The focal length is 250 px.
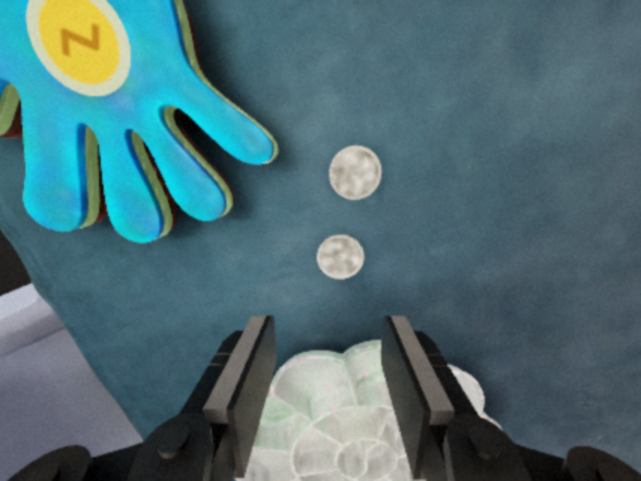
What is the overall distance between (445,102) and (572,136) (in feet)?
0.20

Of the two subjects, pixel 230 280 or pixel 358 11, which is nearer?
pixel 358 11

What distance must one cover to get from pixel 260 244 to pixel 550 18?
0.16m

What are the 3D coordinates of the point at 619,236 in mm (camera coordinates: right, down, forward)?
(155, -2, 124)

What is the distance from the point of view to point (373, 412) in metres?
0.16

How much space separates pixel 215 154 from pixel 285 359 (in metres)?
0.12

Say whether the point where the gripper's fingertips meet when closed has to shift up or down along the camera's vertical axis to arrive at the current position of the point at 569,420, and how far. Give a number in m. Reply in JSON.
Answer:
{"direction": "down", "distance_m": 0.085}

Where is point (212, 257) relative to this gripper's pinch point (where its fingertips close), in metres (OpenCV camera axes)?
(-0.061, -0.028, 0.050)

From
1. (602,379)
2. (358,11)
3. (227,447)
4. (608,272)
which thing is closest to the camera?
(227,447)

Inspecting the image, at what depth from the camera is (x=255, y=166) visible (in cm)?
12.1

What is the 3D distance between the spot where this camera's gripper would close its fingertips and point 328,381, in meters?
0.09

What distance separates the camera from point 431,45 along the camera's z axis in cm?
10.3

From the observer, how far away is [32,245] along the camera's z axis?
13.9 cm

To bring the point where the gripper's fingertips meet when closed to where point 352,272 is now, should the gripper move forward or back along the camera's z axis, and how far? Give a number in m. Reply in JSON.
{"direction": "forward", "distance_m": 0.047}

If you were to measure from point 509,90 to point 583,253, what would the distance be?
0.09m

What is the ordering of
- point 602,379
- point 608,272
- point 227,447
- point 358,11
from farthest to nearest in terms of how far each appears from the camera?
1. point 602,379
2. point 608,272
3. point 358,11
4. point 227,447

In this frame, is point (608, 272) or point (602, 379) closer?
point (608, 272)

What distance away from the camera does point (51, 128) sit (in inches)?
3.99

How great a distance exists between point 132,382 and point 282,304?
0.12 m

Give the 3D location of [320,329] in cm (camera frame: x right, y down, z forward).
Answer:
(0.0, 5.3, 14.8)

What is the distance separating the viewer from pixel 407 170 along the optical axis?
0.390 ft

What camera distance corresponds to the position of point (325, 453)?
0.17 meters

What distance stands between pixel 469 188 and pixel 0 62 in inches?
7.63

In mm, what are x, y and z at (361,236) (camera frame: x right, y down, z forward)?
(21, -2, 130)

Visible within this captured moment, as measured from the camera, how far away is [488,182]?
0.12 m

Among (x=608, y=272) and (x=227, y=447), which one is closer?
(x=227, y=447)

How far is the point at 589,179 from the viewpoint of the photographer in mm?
117
